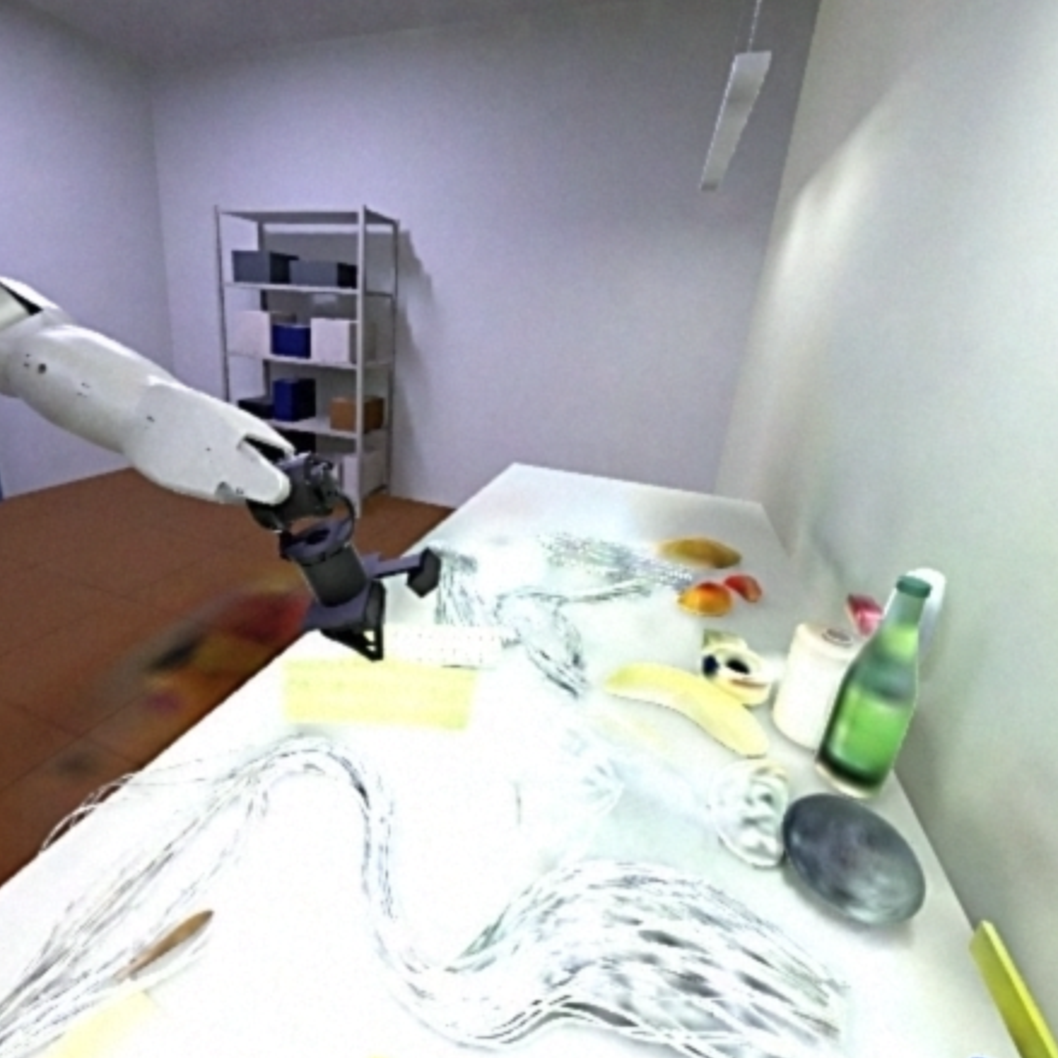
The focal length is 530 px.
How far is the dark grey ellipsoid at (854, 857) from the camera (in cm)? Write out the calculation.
Actual span ≈ 10.0 cm
Edges: (817, 895), (889, 823)
Apparent span = √((889 − 817)² + (895 − 823)²) = 102 px
Depth = focal length × actual span ÷ apparent span = 530 × 10.0 ÷ 102 = 52.0 cm
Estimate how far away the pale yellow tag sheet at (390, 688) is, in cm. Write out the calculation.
Actual span ≈ 22.4 cm
Edges: (280, 682), (474, 693)
Apparent span = √((474 − 280)² + (693 − 682)²) = 194 px
Depth = focal length × actual span ÷ apparent span = 530 × 22.4 ÷ 194 = 61.2 cm
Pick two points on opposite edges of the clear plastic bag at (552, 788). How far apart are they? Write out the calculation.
Actual span ≈ 27.5 cm
Edges: (470, 787), (700, 791)
Apparent span = √((700 − 470)² + (791 − 787)²) = 230 px
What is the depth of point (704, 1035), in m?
0.39
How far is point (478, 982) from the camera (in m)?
0.41
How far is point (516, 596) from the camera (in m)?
1.05
